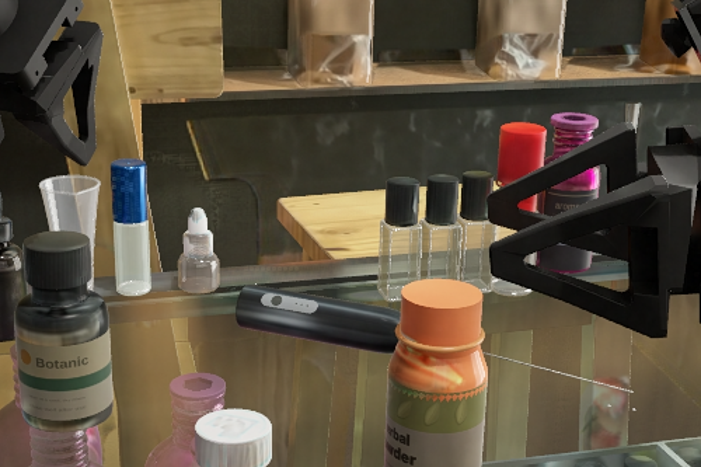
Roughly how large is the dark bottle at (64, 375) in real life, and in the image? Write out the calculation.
Real size ≈ 8.1 cm
Edges: (60, 290), (67, 431)
Size in the image = √((67 − 60)² + (431 − 290)²) = 141 px
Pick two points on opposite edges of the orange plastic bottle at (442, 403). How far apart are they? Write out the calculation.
Real size ≈ 4.7 cm
Edges: (387, 401), (484, 405)
Size in the image = √((484 − 387)² + (405 − 401)²) = 97 px
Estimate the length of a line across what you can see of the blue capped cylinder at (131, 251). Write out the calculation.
Real size ≈ 5.3 cm
Edges: (130, 224), (133, 295)
Size in the image = √((133 − 130)² + (295 − 224)²) = 71 px
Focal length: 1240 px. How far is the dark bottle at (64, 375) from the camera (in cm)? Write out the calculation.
Distance = focal length × real size / size in the image = 1240 × 8.1 / 141 = 71.2 cm
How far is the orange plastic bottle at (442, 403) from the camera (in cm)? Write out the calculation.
Distance = focal length × real size / size in the image = 1240 × 4.7 / 97 = 60.1 cm
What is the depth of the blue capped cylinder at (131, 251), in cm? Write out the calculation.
Distance = focal length × real size / size in the image = 1240 × 5.3 / 71 = 92.6 cm
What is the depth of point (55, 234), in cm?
69.0
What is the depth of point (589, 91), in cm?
197.3
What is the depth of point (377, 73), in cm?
180.9
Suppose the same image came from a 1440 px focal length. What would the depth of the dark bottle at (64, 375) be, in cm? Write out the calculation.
Distance = focal length × real size / size in the image = 1440 × 8.1 / 141 = 82.7 cm
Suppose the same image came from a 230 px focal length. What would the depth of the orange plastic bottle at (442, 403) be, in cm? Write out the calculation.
Distance = focal length × real size / size in the image = 230 × 4.7 / 97 = 11.1 cm
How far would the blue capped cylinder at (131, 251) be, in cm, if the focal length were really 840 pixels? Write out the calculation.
Distance = focal length × real size / size in the image = 840 × 5.3 / 71 = 62.7 cm
